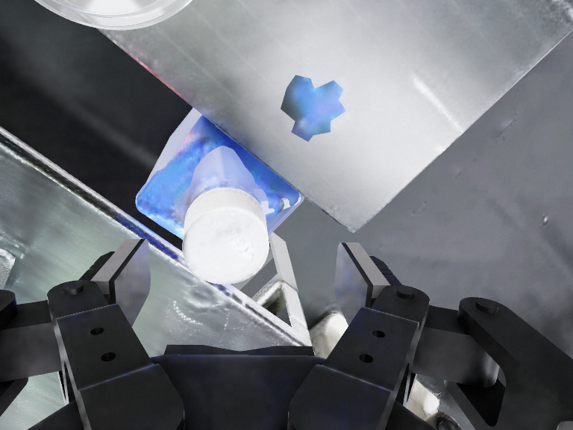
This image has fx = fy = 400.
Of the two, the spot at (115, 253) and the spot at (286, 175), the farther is the spot at (286, 175).
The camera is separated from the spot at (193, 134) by 20.3 cm.
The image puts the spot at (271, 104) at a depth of 18.8 cm.
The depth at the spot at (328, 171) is 20.6 cm.
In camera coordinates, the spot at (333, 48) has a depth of 18.1 cm.
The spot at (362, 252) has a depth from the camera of 13.8 cm.
